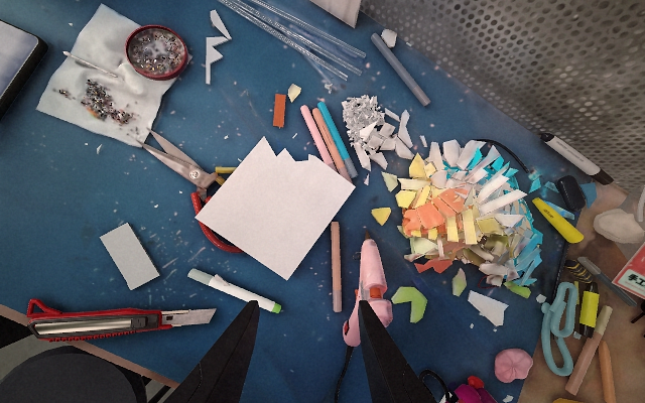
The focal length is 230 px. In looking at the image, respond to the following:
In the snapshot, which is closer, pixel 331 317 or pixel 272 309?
pixel 272 309

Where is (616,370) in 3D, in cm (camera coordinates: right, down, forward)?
(49.4, 28.4, 38.9)

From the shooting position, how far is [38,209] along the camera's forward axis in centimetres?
27.7

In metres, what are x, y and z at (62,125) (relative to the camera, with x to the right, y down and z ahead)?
(-0.324, -0.095, 0.289)

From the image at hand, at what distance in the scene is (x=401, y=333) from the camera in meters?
0.334

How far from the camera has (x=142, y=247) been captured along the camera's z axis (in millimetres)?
287

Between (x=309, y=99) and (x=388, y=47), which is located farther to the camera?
(x=388, y=47)

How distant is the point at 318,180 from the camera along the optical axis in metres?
0.303

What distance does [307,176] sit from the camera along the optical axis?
303mm

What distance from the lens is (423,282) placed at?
347mm

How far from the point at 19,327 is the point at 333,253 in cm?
61.9

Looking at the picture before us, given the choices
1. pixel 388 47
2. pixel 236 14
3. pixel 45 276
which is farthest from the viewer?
pixel 388 47

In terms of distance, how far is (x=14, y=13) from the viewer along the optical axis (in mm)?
292

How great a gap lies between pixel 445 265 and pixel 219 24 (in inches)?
18.49

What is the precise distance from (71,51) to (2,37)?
0.066 m

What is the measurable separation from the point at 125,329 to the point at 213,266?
112 mm

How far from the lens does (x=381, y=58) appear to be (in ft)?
1.218
